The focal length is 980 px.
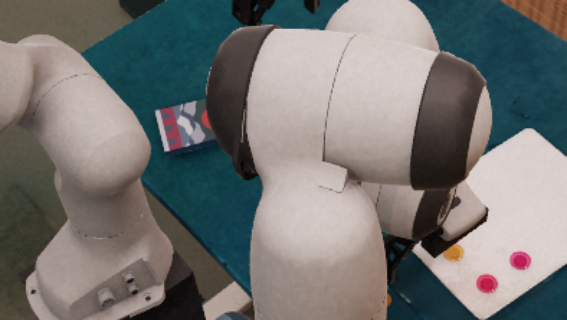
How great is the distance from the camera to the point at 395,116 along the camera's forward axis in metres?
0.70

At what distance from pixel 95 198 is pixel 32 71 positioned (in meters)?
0.20

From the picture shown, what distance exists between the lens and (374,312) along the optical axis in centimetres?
76.9

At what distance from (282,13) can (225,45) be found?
1.07m

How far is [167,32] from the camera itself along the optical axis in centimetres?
179.4

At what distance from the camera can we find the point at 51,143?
115.1cm

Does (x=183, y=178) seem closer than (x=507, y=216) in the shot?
No

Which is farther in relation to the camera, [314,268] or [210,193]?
[210,193]

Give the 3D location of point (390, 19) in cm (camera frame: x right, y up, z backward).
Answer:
(8.7, 11.4, -80.3)

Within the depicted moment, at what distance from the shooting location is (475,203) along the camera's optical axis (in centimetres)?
121.1

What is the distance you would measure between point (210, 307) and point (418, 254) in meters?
0.89

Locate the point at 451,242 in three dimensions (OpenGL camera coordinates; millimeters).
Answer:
(208, -103, -1226)

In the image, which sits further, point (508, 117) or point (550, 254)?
point (508, 117)

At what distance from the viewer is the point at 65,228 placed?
1382mm

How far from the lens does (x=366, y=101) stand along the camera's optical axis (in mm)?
703

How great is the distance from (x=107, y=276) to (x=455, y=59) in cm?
77.0

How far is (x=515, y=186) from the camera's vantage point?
1.51 meters
